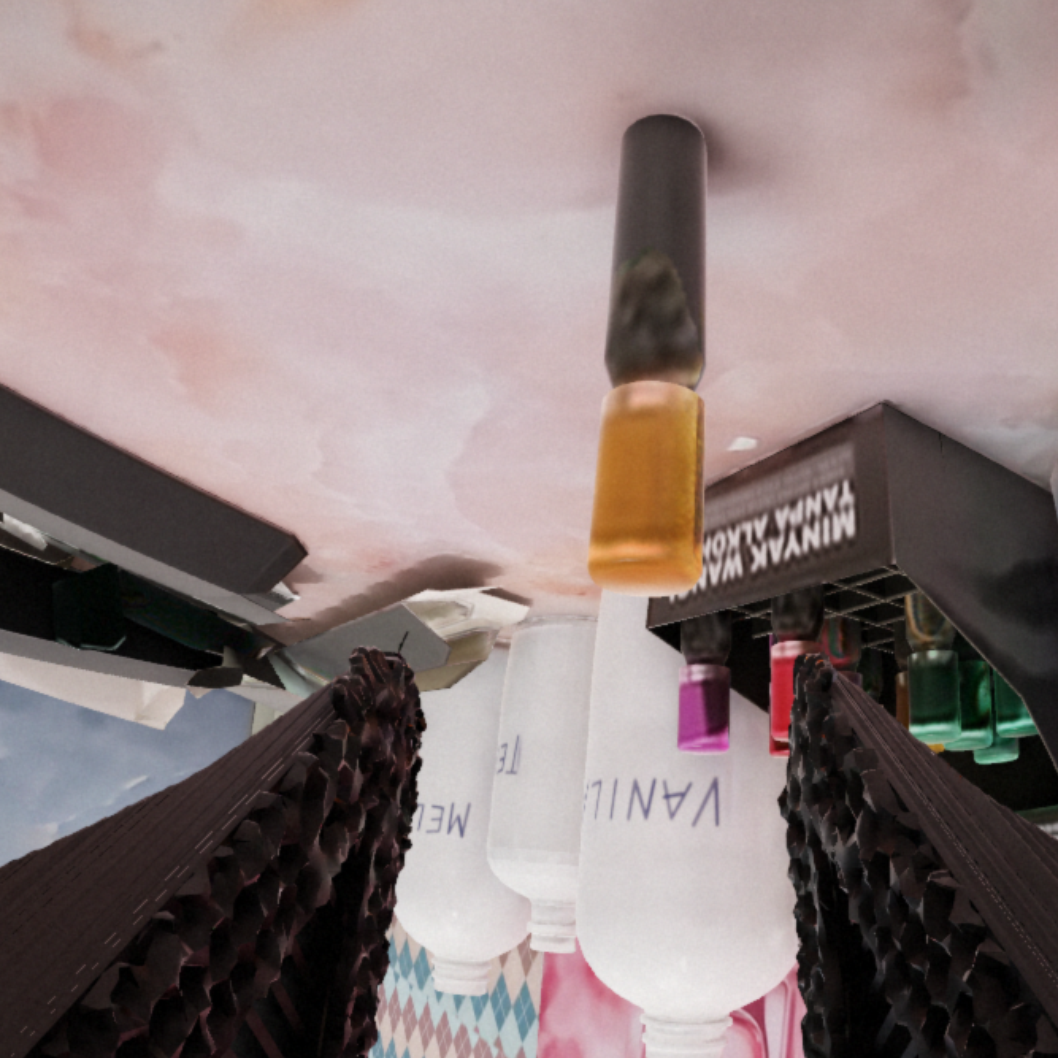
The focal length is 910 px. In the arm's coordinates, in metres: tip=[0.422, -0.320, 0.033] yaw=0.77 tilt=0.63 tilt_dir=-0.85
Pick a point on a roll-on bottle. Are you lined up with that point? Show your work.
Roll-on bottle: at (628, 475)
Going straight down, the gripper lands at: (641, 51)
Offset right in the image ~ 0.002 m
Offset up in the image ~ -0.014 m
Image right, in the arm's axes = (cos(yaw), sin(yaw)) = (cos(0.77), sin(0.77)) = (0.718, 0.696)
Image up, in the arm's axes = (-sin(yaw), cos(yaw)) = (-0.696, 0.718)
Move = offset right * image right + offset up * image up = 0.002 * (0.718, 0.696) + (-0.014) * (-0.696, 0.718) = (0.011, -0.009) m
Goal = tip + move = (0.422, -0.320) + (0.011, -0.009) = (0.433, -0.329) m
Distance to move = sqrt(0.011**2 + (-0.009)**2) = 0.014 m
Lined up (within 0.02 m)? 0.014 < 0.02, so yes
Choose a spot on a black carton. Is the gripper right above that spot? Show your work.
Black carton: at (61, 497)
Going straight down, the gripper lands at: (641, 51)
Offset right in the image ~ -0.218 m
Offset up in the image ~ -0.180 m
Image right, in the arm's axes = (cos(yaw), sin(yaw)) = (cos(0.77), sin(0.77)) = (0.718, 0.696)
Image up, in the arm's axes = (-sin(yaw), cos(yaw)) = (-0.696, 0.718)
Move = offset right * image right + offset up * image up = -0.218 * (0.718, 0.696) + (-0.180) * (-0.696, 0.718) = (-0.031, -0.281) m
Goal = tip + move = (0.422, -0.320) + (-0.031, -0.281) = (0.391, -0.601) m
Distance to move = sqrt((-0.031)**2 + (-0.281)**2) = 0.283 m
Lined up (within 0.02 m)? 0.283 >= 0.02, so no
